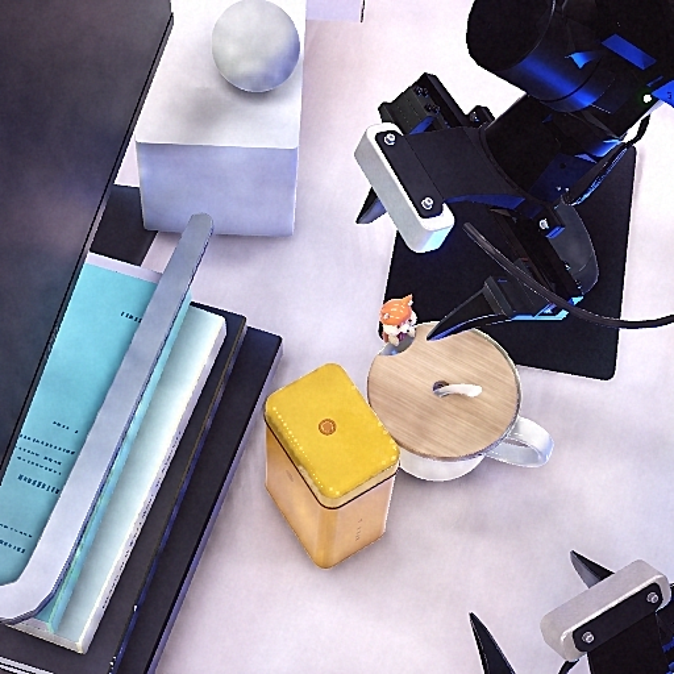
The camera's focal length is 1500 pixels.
- what's the gap in depth from the surface at (625, 658) to the surface at (433, 302)
A. 0.17 metres
B. 0.30 metres
- B
- Does the yellow tin box seen at (316, 529) lie beyond 0.46 metres of the camera?
A. No
B. Yes
- B
- Tell me the distance from the camera to the surface at (108, 365).
A. 0.99 metres
B. 2.16 metres
- A
- In three-dimensional space, how far apart are the grey ball seen at (263, 28) and the black book seen at (128, 600)?
A. 0.22 metres
B. 0.40 metres
C. 0.12 metres
D. 0.06 metres
- B
- Distance between the surface at (108, 365) and the yellow tin box seen at (316, 529) please
A. 0.18 metres
B. 0.29 metres
- A
